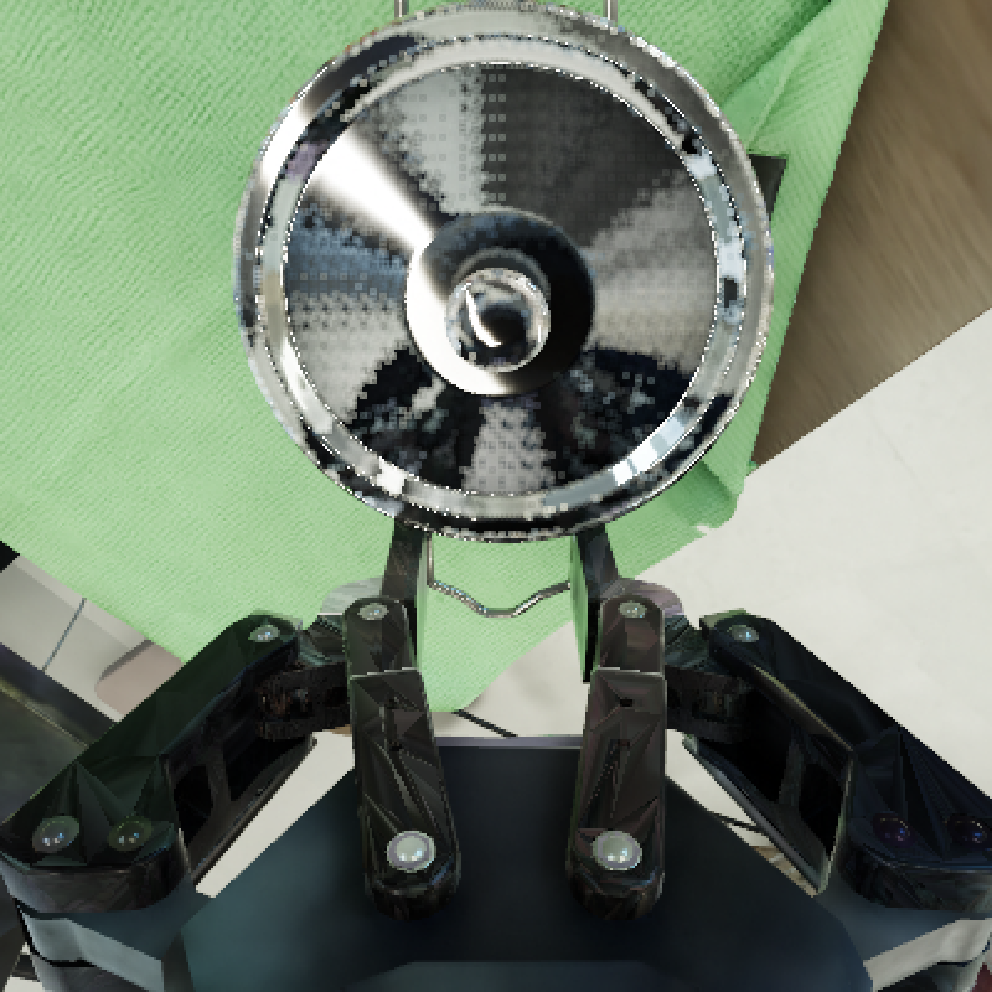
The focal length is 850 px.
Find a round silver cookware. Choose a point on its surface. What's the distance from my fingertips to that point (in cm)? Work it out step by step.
Where the fingertips would meet: pixel (499, 546), depth: about 20.1 cm
Round silver cookware: pixel (519, 311), depth: about 14.7 cm
Forward = object depth - fingertip depth = 14.7 - 20.1 = -5.4 cm
Right of the fingertips: about 0.2 cm
Down from the fingertips: about -4.4 cm
Total distance = sqrt(forward^2 + right^2 + down^2) = sqrt((-5.4)^2 + 0.2^2 + (-4.4)^2) = 7.0 cm
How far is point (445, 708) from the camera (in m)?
0.292
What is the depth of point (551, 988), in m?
0.069
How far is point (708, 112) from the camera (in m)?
0.140
